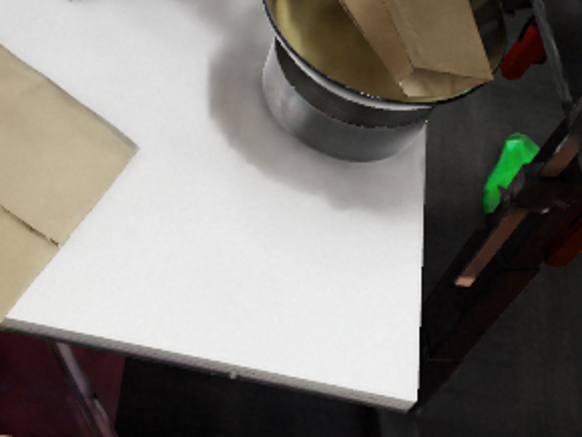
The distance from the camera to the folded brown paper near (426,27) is 71.4 cm.
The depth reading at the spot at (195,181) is 76.2 cm.
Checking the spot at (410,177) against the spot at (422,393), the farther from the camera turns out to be the spot at (422,393).
